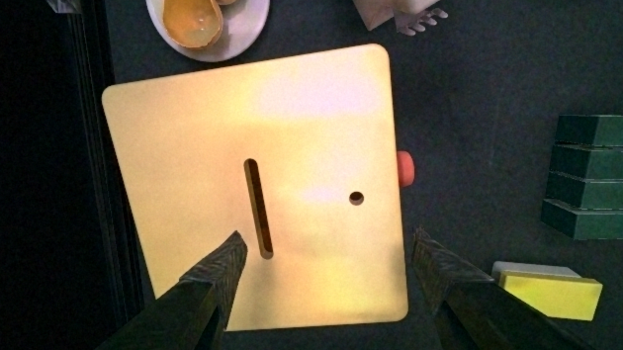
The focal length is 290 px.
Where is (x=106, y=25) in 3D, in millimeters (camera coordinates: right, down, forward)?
(-176, -128, 250)

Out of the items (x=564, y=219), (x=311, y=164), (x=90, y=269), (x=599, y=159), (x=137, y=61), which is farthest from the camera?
(x=90, y=269)

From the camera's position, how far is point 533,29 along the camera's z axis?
0.734 ft

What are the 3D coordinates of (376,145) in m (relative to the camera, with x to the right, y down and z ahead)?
(0.032, -0.015, 0.145)

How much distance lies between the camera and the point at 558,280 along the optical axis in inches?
9.20

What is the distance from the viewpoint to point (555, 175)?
0.778ft

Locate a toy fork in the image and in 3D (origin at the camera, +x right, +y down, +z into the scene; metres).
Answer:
(401, 19), at (0.050, -0.086, 0.160)

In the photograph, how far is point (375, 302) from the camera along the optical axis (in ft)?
0.54

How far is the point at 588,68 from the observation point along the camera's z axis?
0.23 meters

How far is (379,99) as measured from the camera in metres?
0.14

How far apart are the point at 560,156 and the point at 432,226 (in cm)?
11.3

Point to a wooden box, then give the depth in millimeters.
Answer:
(328, 213), 155 millimeters

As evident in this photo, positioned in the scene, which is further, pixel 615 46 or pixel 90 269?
pixel 90 269

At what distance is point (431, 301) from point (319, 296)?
8.0cm

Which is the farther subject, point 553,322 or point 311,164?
point 311,164

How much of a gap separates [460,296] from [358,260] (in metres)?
0.08

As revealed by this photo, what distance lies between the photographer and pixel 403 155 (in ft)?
0.63

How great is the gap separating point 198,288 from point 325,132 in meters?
0.09

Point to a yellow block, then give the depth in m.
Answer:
(514,267), 0.253 m

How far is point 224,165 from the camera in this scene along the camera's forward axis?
0.15 meters
